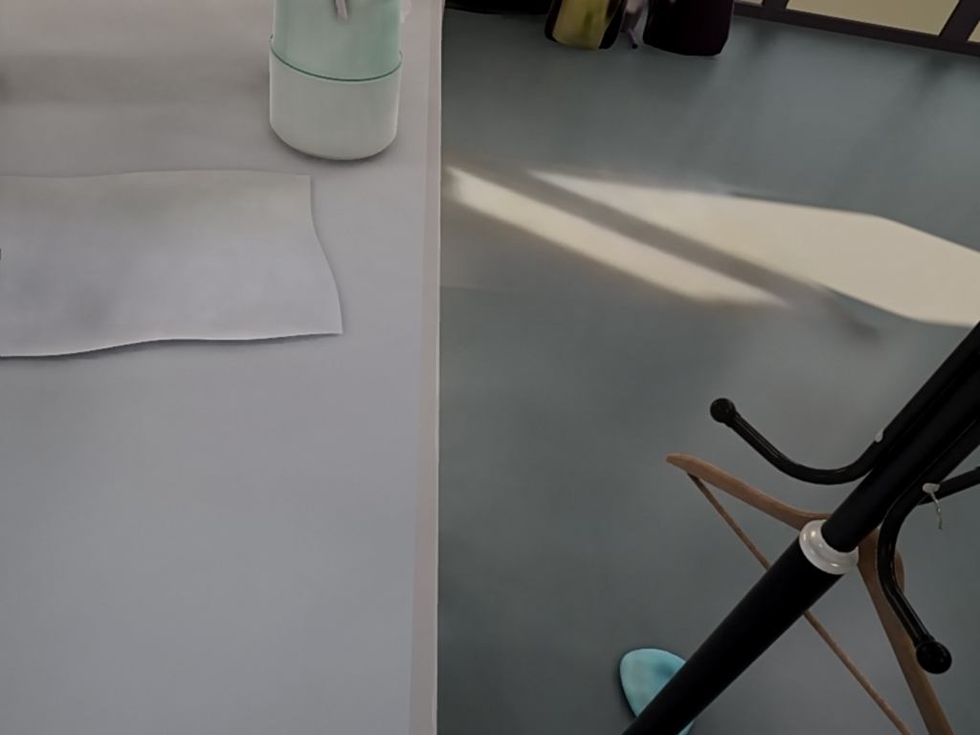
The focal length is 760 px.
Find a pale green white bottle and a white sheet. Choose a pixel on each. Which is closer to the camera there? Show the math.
Pale green white bottle: at (320, 81), depth: about 54.7 cm
White sheet: at (229, 253), depth: about 49.5 cm
Comparison: 49.5 < 54.7
Closer to the camera: white sheet
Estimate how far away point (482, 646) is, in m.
1.580
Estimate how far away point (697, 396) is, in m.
2.209
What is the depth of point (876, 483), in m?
0.596
